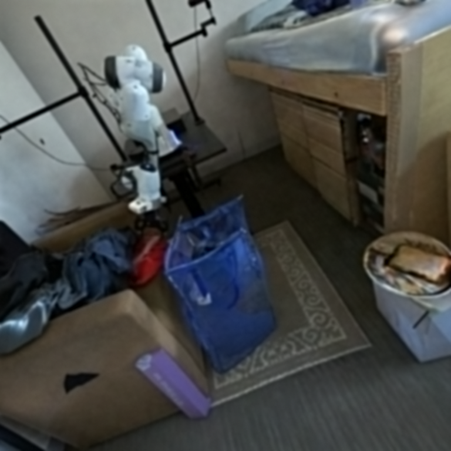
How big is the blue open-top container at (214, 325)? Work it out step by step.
Real size ≈ 67.4 cm
Edges: (197, 217), (242, 361)
Apparent size = √((242 − 197)² + (361 − 217)²) = 151 px
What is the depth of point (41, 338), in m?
0.788
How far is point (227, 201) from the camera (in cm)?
241.9
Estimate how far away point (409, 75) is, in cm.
71.4
